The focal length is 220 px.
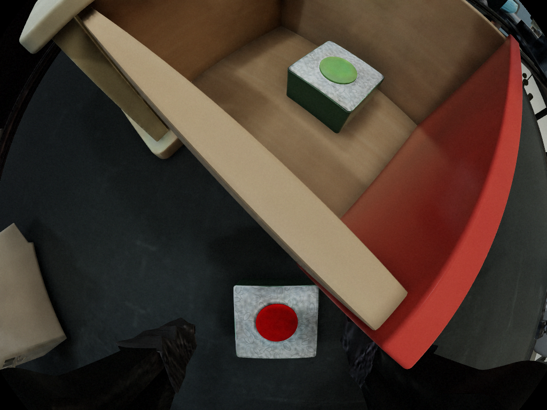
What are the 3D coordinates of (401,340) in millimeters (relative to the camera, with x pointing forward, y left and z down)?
(15, -12, 13)

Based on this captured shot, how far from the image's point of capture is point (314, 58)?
0.303 feet

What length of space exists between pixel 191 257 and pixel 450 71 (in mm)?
165

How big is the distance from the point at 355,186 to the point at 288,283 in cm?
5.6

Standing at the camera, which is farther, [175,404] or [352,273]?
[175,404]

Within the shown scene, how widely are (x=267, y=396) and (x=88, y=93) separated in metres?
0.29

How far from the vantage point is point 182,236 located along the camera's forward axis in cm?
11.6

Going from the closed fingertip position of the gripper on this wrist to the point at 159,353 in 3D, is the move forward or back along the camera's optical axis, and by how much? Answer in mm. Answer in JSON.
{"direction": "back", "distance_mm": 29}

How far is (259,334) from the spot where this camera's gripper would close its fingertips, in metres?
0.009

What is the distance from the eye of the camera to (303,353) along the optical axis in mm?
84

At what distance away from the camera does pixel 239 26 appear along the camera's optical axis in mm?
103

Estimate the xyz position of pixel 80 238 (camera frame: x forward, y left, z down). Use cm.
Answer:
(11.6, 14.0, 2.5)

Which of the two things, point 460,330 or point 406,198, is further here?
point 460,330

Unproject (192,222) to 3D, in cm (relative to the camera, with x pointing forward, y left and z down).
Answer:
(11.8, 4.6, 1.0)

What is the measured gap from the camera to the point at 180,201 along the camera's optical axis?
0.393ft

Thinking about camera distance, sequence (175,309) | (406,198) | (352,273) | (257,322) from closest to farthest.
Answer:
(352,273)
(406,198)
(257,322)
(175,309)

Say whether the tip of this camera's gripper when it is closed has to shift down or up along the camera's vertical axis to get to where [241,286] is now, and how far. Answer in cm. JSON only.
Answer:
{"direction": "up", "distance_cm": 1.8}

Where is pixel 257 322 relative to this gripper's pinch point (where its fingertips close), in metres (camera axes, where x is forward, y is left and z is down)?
(0.006, 0.005, -0.002)

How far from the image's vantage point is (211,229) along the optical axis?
11.7 centimetres

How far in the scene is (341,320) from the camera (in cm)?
10.7

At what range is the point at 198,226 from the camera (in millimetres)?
117

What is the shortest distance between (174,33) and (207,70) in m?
0.04

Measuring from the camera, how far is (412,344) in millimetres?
15

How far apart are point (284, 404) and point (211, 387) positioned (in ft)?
0.15

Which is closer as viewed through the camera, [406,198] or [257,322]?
[406,198]

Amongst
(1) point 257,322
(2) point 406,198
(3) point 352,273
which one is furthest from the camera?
(1) point 257,322

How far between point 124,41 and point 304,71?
0.08 m
